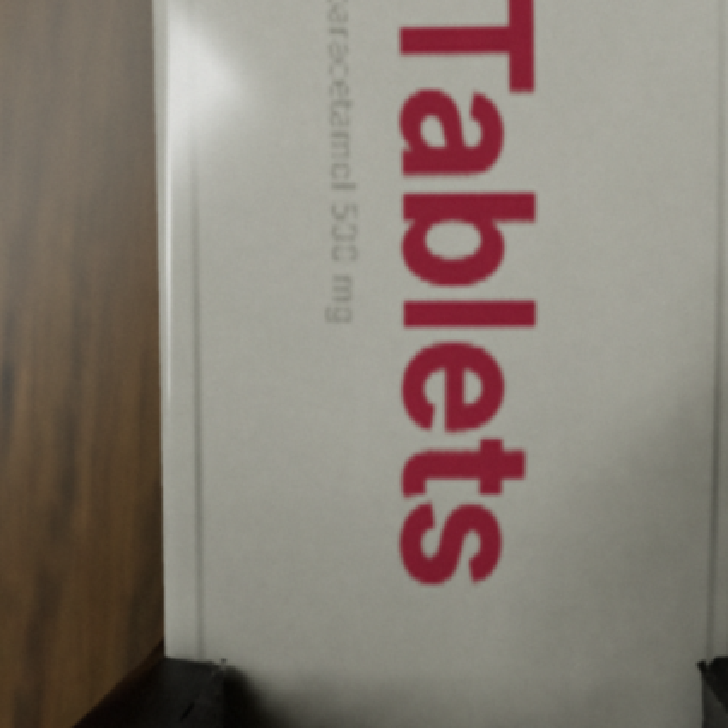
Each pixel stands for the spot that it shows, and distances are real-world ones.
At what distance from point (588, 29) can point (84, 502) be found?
99 millimetres

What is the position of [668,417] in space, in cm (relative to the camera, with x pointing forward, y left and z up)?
(7.7, -2.4, -0.4)

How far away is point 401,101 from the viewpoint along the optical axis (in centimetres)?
7.7

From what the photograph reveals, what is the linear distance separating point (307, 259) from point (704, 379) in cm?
3.2

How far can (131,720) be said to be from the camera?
2.85 inches

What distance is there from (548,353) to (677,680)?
0.028 metres

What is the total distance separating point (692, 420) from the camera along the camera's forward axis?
3.04 inches

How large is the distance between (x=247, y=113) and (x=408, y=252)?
0.017m

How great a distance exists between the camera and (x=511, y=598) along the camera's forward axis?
7.9 centimetres

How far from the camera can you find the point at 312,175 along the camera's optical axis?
78 mm

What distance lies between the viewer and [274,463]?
0.263ft

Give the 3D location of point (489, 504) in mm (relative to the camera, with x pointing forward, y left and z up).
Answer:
(79, -10, -11)

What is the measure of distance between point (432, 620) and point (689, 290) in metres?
0.033

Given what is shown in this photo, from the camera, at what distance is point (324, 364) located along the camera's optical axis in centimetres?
7.9

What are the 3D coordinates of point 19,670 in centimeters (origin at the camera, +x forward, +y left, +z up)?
(14.6, 4.9, -4.4)

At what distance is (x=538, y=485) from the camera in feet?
0.257

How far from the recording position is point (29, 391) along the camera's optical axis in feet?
0.468
